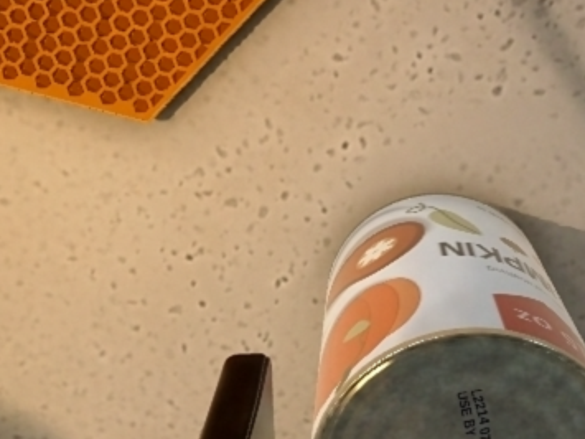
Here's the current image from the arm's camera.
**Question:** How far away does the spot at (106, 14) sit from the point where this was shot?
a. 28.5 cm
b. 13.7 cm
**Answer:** a

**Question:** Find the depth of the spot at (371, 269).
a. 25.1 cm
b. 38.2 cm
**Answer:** a

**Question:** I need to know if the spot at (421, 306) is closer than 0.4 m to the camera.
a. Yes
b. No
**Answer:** a

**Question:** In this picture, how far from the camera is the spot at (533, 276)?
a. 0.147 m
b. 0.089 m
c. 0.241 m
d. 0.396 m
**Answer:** c

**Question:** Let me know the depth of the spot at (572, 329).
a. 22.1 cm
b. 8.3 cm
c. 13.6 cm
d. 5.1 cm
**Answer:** a

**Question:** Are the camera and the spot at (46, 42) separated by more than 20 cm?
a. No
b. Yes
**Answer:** b

